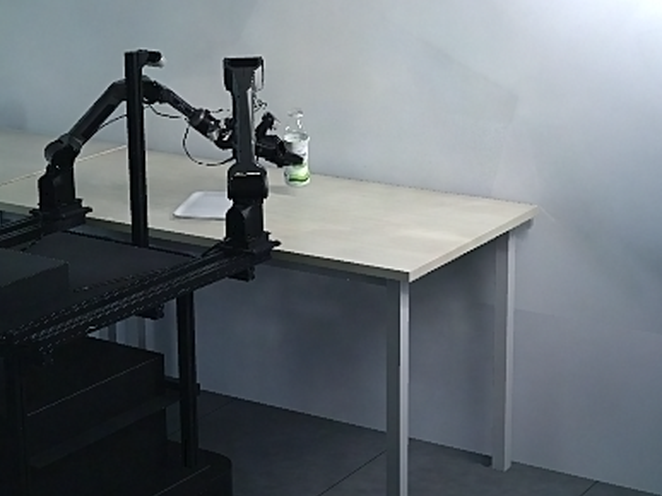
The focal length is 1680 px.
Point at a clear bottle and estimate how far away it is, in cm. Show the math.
Location: (298, 173)
Edge pixels: (295, 106), (295, 188)
Span in pixels = 188 - 106 = 82 px
Real span ≈ 22.5 cm
Distance from the camera = focal length × real span / span in pixels = 1680 × 22.5 / 82 = 461.0 cm
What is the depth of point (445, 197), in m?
4.589
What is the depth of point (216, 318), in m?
5.191
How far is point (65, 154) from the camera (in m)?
4.334
